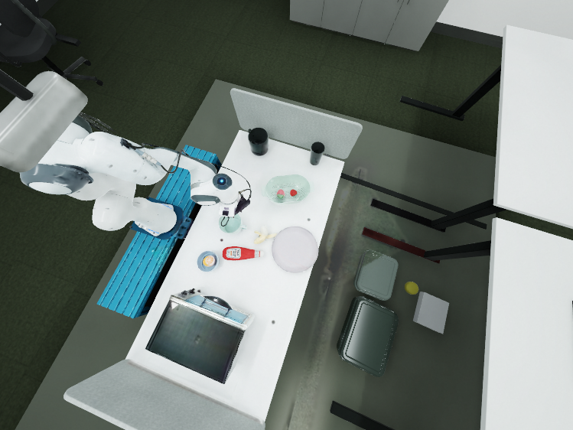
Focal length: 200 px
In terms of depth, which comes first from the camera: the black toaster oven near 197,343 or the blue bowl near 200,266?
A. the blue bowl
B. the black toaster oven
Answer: B
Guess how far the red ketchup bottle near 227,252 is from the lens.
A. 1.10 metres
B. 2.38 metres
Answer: A
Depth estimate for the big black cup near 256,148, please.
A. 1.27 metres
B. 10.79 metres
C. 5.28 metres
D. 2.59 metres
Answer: A
